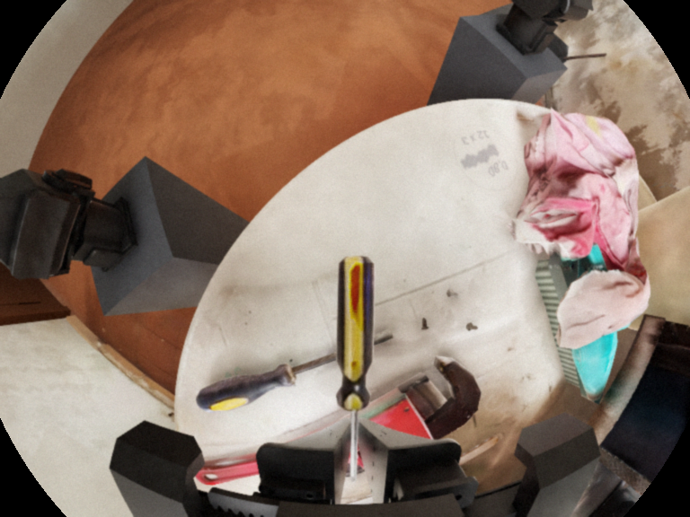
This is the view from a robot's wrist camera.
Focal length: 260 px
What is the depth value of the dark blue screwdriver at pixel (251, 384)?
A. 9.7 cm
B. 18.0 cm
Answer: B.
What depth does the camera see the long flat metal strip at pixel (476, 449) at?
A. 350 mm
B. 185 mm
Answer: B.
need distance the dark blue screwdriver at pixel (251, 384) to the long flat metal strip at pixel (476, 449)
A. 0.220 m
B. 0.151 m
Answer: A.
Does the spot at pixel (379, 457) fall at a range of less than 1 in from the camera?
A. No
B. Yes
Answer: A.
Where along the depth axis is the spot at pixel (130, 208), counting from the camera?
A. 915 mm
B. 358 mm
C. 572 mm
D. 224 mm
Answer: D.
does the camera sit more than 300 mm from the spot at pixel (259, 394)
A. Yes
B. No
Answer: B.
